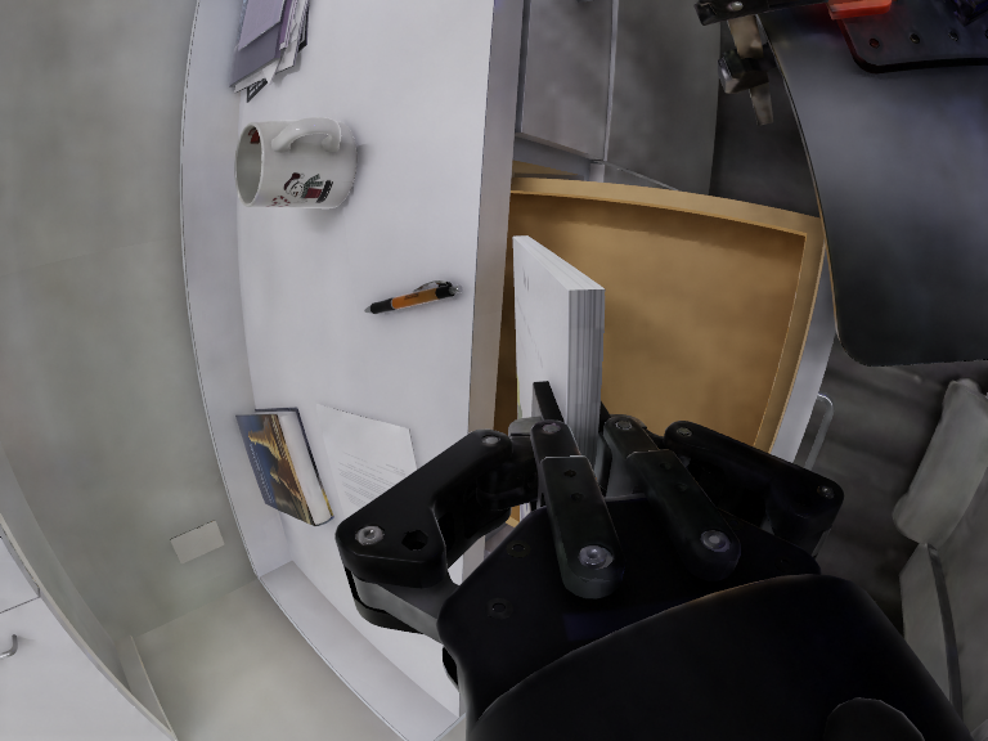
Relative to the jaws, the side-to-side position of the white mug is 212 millimeters left.
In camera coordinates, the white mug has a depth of 349 millimeters.
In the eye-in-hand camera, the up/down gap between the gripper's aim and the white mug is 118 millimeters up.
